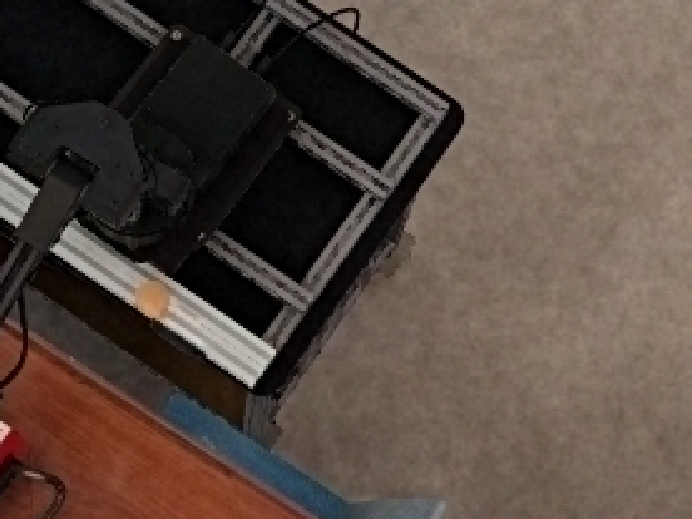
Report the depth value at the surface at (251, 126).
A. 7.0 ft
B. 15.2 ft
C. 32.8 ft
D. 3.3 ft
A
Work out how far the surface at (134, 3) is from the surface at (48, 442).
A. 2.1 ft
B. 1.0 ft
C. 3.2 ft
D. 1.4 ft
D
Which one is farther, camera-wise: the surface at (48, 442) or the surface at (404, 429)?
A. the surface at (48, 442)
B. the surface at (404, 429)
B
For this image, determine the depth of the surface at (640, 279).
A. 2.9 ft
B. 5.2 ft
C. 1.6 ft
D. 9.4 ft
D
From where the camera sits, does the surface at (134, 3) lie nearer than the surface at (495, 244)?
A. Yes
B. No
A
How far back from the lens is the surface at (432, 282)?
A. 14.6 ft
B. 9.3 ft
B
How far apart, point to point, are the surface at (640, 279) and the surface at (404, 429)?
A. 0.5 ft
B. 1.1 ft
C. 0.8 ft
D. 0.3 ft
B
